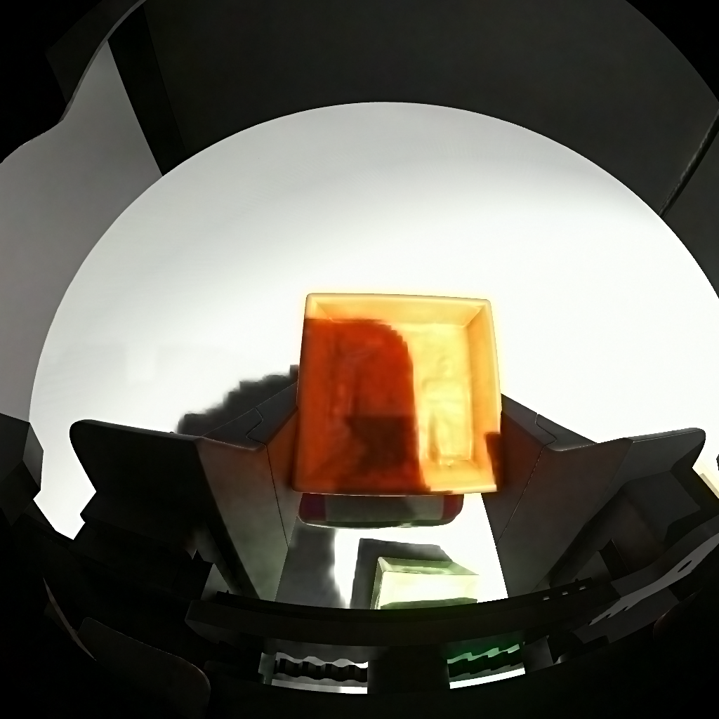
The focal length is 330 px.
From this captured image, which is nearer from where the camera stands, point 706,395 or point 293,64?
point 706,395

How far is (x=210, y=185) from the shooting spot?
376 mm

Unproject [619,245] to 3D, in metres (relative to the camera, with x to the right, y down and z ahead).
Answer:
(0.362, -0.159, 0.334)

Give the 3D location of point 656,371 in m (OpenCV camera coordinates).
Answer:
(0.321, 0.013, 0.250)

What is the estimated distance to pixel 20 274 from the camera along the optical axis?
0.362 metres

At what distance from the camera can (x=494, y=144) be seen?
1.421ft

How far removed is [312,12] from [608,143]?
2.460ft

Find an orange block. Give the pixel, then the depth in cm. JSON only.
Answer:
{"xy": [357, 432], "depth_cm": 8.2}

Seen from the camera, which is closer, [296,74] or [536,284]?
[536,284]

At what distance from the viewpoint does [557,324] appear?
0.896 feet

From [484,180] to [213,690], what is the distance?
0.487 meters

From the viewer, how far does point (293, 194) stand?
35.6 centimetres

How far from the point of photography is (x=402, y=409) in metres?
0.082

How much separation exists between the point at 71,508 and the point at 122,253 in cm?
30.3

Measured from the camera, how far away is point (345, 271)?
29.8 cm

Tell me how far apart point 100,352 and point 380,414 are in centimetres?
32.6

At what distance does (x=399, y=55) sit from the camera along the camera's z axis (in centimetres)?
48.3

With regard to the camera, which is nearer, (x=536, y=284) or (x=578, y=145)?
(x=536, y=284)
